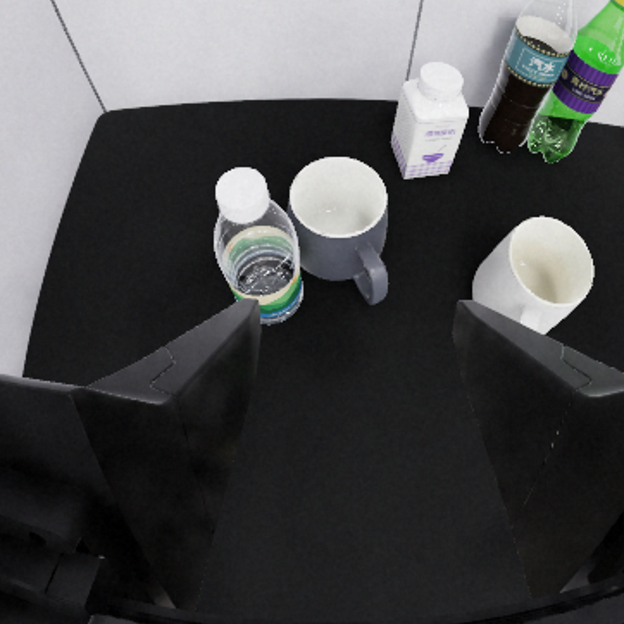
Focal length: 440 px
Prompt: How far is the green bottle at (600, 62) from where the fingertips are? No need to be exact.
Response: 40 cm

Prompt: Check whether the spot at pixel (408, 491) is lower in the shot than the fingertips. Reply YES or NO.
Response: YES

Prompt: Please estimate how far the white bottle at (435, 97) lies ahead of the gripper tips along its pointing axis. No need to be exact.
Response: 30 cm

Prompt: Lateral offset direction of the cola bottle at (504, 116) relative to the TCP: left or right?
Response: right

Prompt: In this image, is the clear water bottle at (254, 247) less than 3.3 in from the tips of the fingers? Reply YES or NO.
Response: NO

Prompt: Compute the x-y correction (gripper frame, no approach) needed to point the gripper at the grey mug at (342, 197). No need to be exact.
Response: 1 cm to the right; 5 cm down

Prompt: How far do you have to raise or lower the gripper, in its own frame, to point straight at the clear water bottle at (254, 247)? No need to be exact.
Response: 4 cm down

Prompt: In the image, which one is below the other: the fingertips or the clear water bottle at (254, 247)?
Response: the fingertips

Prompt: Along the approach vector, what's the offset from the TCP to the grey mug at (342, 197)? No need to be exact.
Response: 33 cm

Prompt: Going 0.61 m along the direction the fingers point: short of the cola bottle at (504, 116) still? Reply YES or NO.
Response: NO

